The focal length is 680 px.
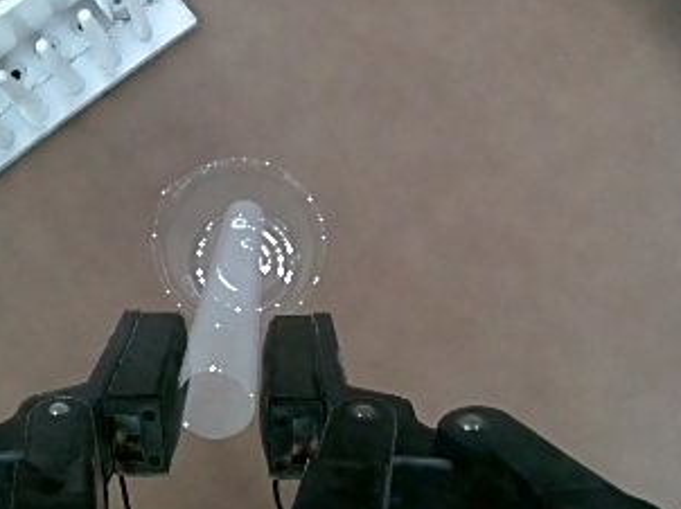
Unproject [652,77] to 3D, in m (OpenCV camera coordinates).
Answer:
(0.225, -0.119, 0.438)

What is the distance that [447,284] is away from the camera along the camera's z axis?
408mm

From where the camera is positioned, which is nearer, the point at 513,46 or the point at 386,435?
the point at 386,435

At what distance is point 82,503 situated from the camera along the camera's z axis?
83mm

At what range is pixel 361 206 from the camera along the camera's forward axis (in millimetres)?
408

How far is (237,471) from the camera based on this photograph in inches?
15.13

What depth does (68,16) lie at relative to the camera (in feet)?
1.298

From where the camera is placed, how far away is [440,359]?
0.403m

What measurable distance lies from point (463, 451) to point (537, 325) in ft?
1.049

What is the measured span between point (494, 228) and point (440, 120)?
0.076 meters

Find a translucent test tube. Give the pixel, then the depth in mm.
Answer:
(222,393), 164 mm

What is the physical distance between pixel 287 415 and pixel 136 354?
0.125 ft

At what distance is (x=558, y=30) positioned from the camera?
0.435 m

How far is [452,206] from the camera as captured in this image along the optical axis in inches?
16.28

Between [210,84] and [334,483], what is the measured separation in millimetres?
350

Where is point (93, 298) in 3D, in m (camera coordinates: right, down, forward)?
(-0.145, 0.029, 0.385)
